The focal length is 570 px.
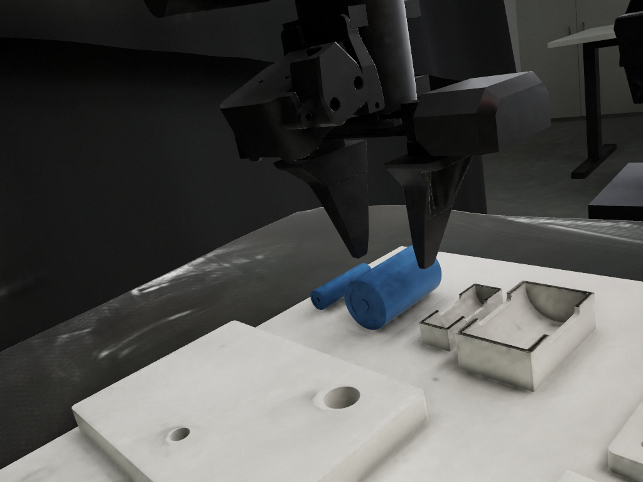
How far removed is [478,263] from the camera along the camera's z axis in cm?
40.5

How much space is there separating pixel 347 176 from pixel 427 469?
18.9 cm

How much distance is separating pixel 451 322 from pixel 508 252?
0.127 metres

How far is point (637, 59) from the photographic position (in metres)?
0.459

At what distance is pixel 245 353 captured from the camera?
316 millimetres

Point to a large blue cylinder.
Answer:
[403,289]

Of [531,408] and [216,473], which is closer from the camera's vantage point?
[216,473]

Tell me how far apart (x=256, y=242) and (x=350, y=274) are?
0.644 ft

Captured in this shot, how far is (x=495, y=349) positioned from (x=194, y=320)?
0.233 m

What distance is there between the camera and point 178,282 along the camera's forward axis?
0.506 meters

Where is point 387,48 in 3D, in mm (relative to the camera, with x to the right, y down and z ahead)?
(33, -97, 290)

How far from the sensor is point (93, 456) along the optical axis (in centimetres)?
27.6

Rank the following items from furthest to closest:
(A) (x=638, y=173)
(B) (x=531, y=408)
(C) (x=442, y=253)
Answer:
(A) (x=638, y=173), (C) (x=442, y=253), (B) (x=531, y=408)

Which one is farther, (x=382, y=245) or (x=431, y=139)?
(x=382, y=245)

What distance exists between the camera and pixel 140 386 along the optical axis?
0.997ft

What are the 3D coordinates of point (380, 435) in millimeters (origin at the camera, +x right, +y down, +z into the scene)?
(24, 79, 234)

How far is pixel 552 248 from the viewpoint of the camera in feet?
1.383

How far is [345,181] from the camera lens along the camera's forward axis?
359 mm
